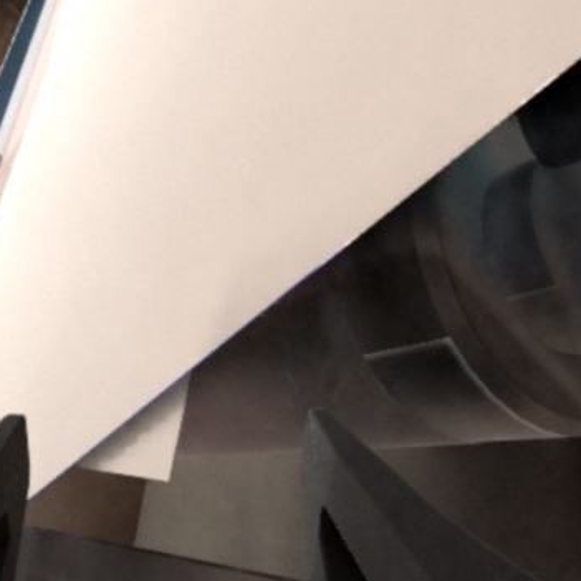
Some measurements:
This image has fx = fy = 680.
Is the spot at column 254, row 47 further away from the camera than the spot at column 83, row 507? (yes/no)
no
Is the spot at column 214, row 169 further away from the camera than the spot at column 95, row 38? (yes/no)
no
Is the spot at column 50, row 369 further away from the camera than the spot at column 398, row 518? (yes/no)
yes
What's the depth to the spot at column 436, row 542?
The spot at column 436, row 542 sits about 7.4 centimeters away.
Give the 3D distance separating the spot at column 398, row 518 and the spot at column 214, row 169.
Approximately 10.0 centimeters.
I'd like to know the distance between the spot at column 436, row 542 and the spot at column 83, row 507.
roughly 178.4 centimeters
